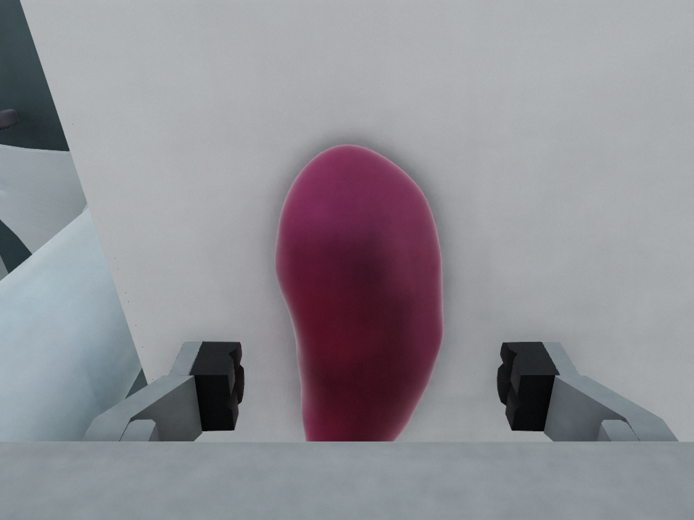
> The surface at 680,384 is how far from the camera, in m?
0.201 metres
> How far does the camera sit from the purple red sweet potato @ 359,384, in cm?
15.3 centimetres
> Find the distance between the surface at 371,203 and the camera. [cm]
13.4 centimetres
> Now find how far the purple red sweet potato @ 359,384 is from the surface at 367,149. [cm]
6.3 centimetres
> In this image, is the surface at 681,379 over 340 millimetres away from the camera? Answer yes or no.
no
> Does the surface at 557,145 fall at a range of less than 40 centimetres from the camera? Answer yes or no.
yes
